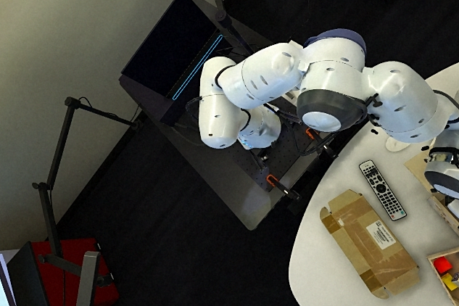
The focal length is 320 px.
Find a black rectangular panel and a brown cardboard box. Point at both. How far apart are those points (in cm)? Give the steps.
Black rectangular panel: at (178, 25), depth ≈ 114.4 cm
Brown cardboard box: at (360, 234), depth ≈ 103.2 cm
Gap across the image ≈ 92.6 cm
Depth gap = 114.4 − 103.2 = 11.2 cm
Straight-line distance = √(gap across the image² + depth gap²) = √(92.6² + 11.2²) = 93.3 cm
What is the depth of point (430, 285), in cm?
96.4
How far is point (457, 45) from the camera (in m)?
1.753
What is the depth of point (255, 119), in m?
0.959
